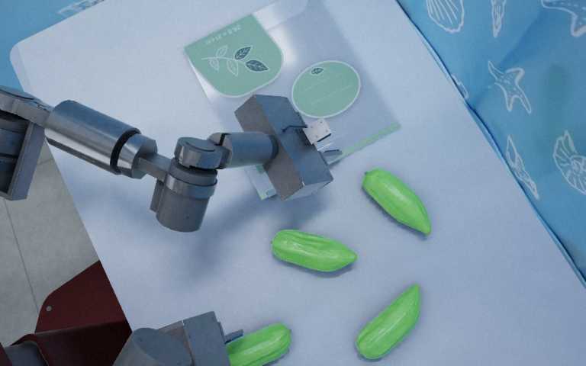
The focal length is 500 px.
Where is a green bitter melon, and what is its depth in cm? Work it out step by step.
Pixel: (381, 332)
Edges: (359, 354), (420, 300)
Span in the image = √((420 − 359)² + (354 − 300)²) = 81 px
Physical span ≈ 12.1 cm
Distance from the camera = focal length × physical span ÷ span in the image = 500 × 12.1 ÷ 81 = 74.7 cm
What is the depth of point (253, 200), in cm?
82.6
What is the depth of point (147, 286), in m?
0.802
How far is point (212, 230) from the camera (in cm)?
81.8
